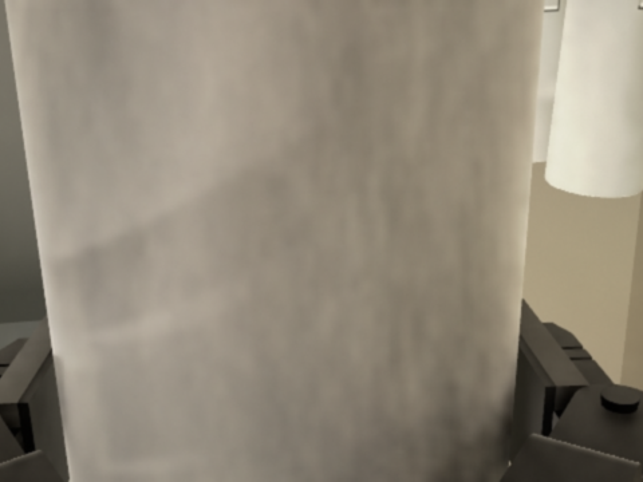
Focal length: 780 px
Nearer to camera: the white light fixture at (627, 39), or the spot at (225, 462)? The spot at (225, 462) is closer.
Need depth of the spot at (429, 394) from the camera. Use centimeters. I'd estimate 10.0 centimetres.
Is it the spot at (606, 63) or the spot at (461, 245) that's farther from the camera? That would be the spot at (606, 63).
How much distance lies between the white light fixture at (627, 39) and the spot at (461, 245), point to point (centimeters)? I get 51.1 centimetres.
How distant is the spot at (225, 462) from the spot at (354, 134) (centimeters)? Roughly 4.4 centimetres in a straight line.
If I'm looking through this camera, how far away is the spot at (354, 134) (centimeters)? 8.5 centimetres.
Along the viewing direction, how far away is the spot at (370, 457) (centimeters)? It's roughly 9.9 centimetres from the lens.
